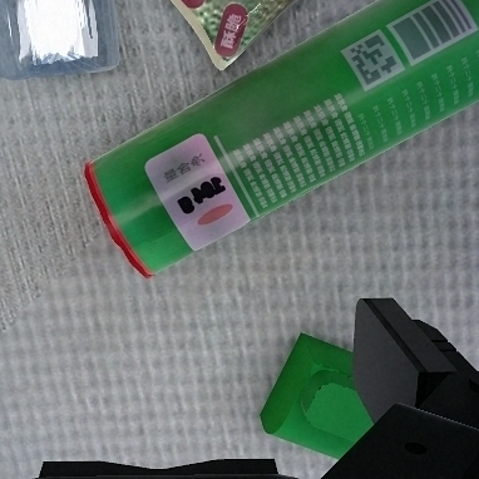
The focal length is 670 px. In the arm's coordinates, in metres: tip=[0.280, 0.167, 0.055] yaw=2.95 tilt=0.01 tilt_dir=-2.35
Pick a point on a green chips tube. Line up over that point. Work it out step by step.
Green chips tube: pixel (361, 93)
Where the gripper would land: (163, 195)
Gap right in the image ≈ 0.086 m
Gap up in the image ≈ 0.043 m
Image right, in the arm's axes = (cos(yaw), sin(yaw)) = (cos(2.95), sin(2.95)) = (-0.982, 0.190)
Image up, in the arm's axes = (-sin(yaw), cos(yaw)) = (-0.190, -0.982)
Move = gap right × image right + gap up × image up = 0.086 × (-0.982, 0.190) + 0.043 × (-0.190, -0.982) = (-0.093, -0.026) m
Target = tip + move = (0.280, 0.167) + (-0.093, -0.026) = (0.187, 0.141) m
Distance to move = √((-0.093)² + (-0.026)²) = 0.097 m
Lined up to begin with (within 0.02 m)? 0.097 ≥ 0.02, so no
